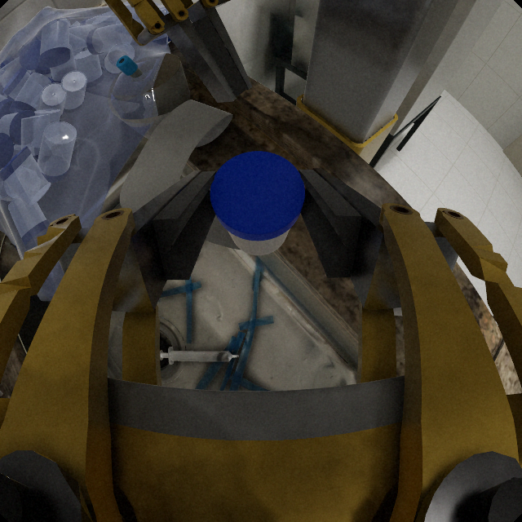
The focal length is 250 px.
Question: Is the syringe leftward or rightward of the gripper?
A) left
B) right
Answer: A) left

Question: What is the distance that the fingertips are from the curled strip at pixel (204, 123)?
A) 13 cm
B) 6 cm
C) 27 cm
Answer: A) 13 cm

Question: The blue strip at pixel (236, 379) within 60 cm of the fingers' ends?
A) Yes
B) No
Answer: A) Yes

Question: How far in the gripper's pointing direction does the syringe lie beyond the fingertips?
A) 4 cm
B) 8 cm
Answer: B) 8 cm

Question: As the gripper's camera sees it, which way, up or down, to aim at the syringe?
A) down
B) up
Answer: A) down

